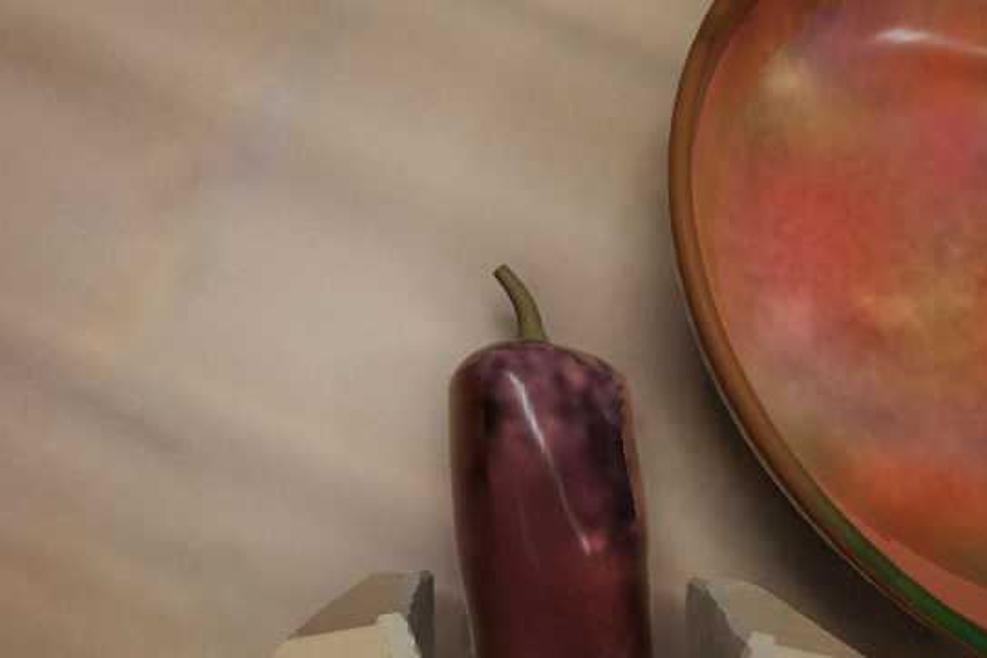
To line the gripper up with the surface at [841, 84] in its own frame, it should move 0.088 metres right and 0.133 metres up.
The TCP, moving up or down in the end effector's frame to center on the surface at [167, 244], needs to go 0.084 metres up.
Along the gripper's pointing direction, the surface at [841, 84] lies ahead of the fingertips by 0.059 metres.
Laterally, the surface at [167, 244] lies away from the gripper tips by 0.102 metres left.
